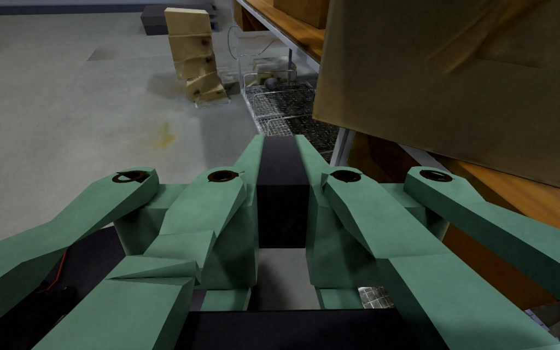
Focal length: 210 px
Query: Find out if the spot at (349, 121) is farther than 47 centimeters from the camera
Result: No
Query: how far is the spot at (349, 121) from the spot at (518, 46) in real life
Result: 18.4 centimeters
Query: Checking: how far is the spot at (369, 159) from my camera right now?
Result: 48.5 centimeters
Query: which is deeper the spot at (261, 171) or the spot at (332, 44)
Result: The spot at (332, 44)
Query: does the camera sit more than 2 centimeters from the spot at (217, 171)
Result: Yes
